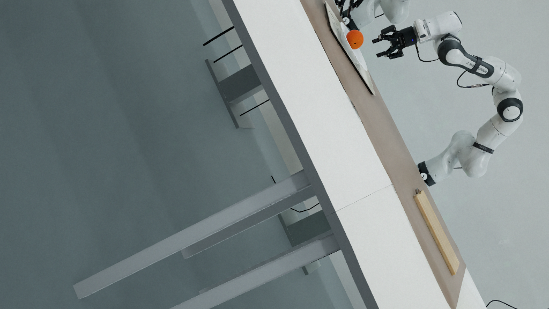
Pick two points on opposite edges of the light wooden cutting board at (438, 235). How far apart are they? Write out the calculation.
True span ≈ 34.3 cm
Edges: (415, 188), (456, 271)
Span in the image = √((456 - 415)² + (271 - 188)²) = 93 px
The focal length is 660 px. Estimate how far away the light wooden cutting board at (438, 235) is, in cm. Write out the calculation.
Distance = focal length · true span / span in the image = 660 · 34.3 / 93 = 243.4 cm
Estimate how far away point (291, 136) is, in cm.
148.4
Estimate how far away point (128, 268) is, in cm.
168.3
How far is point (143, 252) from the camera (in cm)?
166.8
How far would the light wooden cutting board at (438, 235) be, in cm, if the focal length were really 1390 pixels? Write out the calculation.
Distance = focal length · true span / span in the image = 1390 · 34.3 / 93 = 512.7 cm
